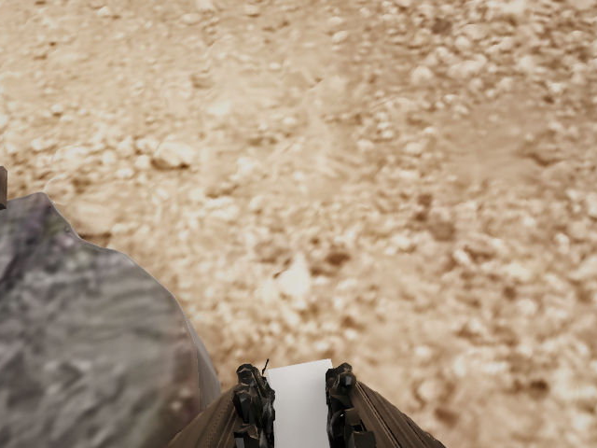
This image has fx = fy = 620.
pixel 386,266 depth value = 13.6 centimetres.
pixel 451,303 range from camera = 13.4 centimetres.
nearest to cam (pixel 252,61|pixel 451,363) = Pixel 451,363.
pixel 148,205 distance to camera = 15.0 centimetres.
